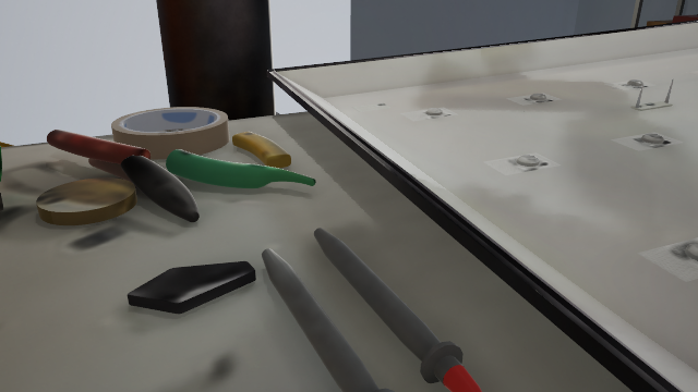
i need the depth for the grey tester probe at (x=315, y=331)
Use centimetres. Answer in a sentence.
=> I'd estimate 18.8 cm.
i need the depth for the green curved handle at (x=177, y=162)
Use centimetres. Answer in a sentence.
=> I'd estimate 34.0 cm.
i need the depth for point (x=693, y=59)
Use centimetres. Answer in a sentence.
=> I'd estimate 63.0 cm.
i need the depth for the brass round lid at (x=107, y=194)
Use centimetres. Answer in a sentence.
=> I'd estimate 30.7 cm.
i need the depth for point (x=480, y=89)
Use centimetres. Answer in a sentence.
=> I'd estimate 53.8 cm.
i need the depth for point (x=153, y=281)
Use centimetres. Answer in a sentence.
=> I'd estimate 22.5 cm.
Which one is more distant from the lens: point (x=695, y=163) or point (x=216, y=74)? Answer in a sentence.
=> Point (x=216, y=74) is deeper.
